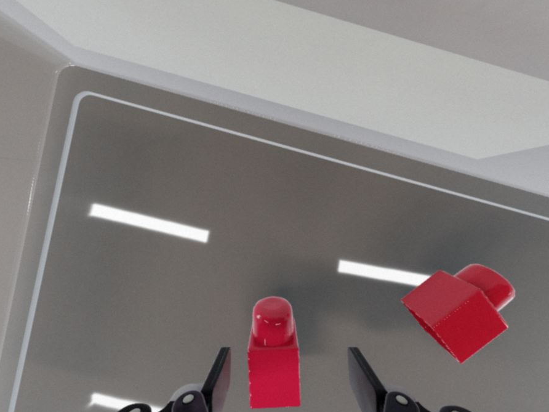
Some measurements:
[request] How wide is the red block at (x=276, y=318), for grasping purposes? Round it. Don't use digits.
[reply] three centimetres
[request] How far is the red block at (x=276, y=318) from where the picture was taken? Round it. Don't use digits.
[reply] twelve centimetres
